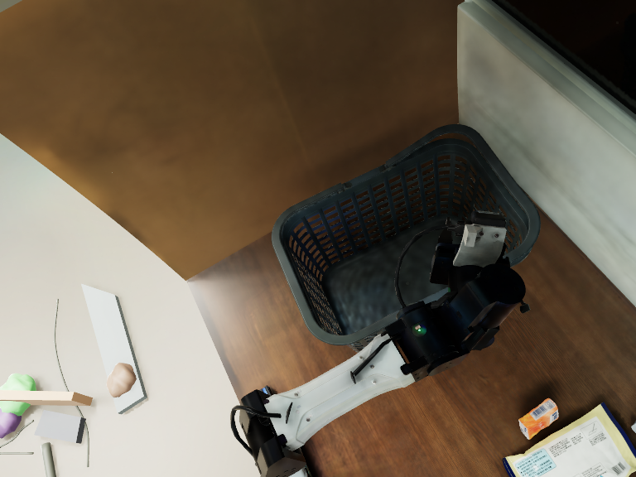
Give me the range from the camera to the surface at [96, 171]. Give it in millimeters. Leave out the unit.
943

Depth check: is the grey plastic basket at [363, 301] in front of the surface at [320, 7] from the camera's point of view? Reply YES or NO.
NO

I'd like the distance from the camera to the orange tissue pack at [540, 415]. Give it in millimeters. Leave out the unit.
953

